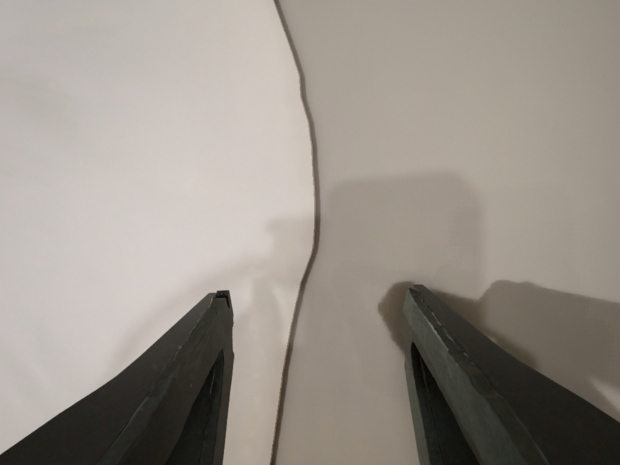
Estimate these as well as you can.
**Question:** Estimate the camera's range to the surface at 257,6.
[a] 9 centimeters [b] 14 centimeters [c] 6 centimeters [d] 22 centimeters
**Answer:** b

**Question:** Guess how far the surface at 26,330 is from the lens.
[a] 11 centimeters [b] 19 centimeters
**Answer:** b

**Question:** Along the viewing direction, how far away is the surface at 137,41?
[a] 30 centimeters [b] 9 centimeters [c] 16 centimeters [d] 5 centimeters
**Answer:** c

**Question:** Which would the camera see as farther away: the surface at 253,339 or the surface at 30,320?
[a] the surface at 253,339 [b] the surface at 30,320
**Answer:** b

